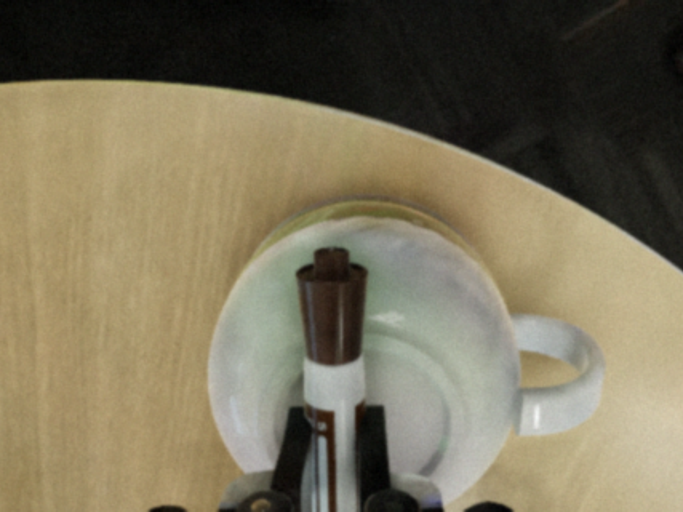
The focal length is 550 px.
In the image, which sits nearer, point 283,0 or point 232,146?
point 232,146

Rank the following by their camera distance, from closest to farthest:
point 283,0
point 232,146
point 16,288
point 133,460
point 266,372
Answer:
1. point 266,372
2. point 232,146
3. point 16,288
4. point 133,460
5. point 283,0

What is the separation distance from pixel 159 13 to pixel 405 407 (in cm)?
91.1

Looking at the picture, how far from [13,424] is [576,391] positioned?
0.885 feet

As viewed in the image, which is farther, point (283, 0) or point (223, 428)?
point (283, 0)

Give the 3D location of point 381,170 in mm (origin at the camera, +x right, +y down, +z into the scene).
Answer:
(18, -37, 240)

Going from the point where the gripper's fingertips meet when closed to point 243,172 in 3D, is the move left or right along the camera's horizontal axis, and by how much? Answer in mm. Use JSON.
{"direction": "left", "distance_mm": 42}

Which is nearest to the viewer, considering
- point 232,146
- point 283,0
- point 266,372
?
point 266,372

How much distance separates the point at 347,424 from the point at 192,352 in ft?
0.47

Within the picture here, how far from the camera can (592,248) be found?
24.4 centimetres

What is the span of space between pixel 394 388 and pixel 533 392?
0.05 m

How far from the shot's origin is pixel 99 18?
911mm

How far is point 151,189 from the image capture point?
0.25 meters

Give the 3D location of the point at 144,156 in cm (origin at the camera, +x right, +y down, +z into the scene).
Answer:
(-8.6, -4.4, 24.4)

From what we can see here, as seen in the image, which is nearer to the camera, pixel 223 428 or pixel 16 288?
pixel 223 428

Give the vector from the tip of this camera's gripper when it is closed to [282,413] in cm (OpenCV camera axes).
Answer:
(-1.8, -0.2, 1.5)

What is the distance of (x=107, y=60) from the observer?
0.93m

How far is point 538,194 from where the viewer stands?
0.24 m

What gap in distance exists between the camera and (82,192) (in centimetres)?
25.0

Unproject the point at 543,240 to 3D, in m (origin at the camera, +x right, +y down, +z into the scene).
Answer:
(0.091, -0.007, 0.245)

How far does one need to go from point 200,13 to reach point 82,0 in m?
0.19

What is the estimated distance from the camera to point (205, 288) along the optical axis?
259 mm

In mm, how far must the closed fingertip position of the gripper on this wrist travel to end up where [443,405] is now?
36

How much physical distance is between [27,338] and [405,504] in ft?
0.75

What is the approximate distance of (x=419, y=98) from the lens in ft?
3.02

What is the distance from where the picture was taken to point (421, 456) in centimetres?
17.8

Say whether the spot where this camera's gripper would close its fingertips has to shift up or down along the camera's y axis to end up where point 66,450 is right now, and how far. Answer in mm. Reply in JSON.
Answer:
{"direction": "down", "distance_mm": 47}
